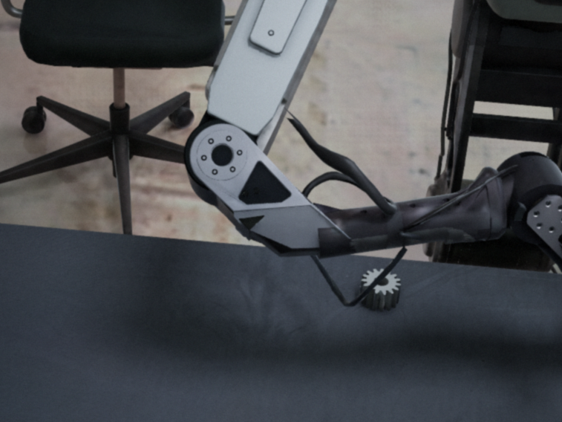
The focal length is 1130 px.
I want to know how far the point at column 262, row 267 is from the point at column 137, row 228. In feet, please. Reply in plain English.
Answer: ~5 ft
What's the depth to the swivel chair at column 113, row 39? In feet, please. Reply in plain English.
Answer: Depth: 8 ft.
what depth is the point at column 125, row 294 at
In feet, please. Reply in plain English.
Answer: Estimated at 4 ft.
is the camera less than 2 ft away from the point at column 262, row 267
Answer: No.
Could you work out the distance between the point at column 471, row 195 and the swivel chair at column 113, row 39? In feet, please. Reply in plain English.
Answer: I get 5 ft.
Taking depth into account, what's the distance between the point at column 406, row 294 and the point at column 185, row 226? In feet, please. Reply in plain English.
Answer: About 5 ft apart.
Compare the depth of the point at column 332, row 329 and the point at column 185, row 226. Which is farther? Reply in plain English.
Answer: The point at column 185, row 226 sits farther back.
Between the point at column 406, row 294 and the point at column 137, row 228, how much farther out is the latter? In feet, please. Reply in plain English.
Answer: Roughly 5 ft.
